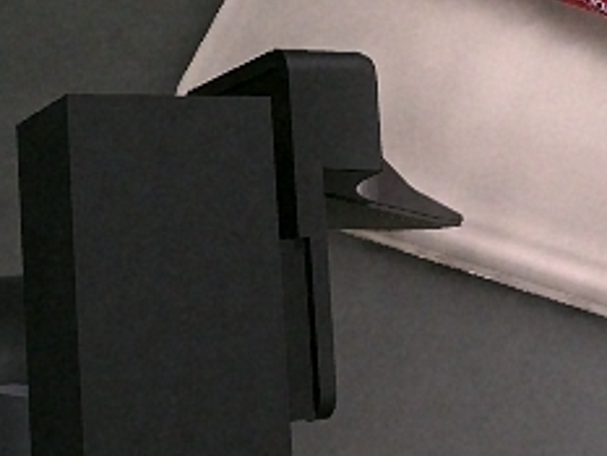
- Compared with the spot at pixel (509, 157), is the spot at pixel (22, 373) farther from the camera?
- No.
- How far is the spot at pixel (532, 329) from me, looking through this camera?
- 47.5 cm.
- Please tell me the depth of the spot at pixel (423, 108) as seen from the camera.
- 49.9 cm.
